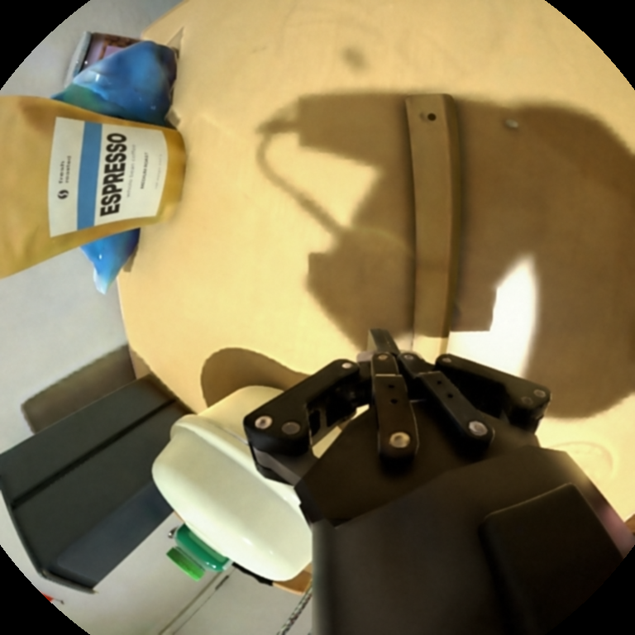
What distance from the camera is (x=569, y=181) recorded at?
3.87 inches

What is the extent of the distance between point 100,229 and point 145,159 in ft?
0.264

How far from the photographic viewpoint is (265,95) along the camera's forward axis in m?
0.168

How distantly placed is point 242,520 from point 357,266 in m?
0.196

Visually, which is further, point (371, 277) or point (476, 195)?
point (371, 277)

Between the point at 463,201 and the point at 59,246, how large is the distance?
0.327 m

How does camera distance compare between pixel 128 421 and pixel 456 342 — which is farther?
pixel 128 421

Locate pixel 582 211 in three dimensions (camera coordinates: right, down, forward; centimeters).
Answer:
(16.5, -6.6, 10.0)

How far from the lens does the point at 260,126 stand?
180 millimetres

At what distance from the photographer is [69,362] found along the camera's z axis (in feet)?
1.101

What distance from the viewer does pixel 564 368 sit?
0.134m

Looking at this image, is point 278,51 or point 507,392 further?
point 278,51

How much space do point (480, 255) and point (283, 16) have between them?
0.264 m

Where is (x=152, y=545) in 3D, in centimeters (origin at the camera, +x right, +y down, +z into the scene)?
(-59.9, 82.7, 59.3)

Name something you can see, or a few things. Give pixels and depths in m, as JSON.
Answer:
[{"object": "wooden spatula", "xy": [433, 121], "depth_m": 0.122}]

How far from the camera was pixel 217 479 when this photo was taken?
0.158 metres

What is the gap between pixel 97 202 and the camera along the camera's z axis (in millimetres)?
168

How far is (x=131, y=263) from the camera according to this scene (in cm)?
34.3
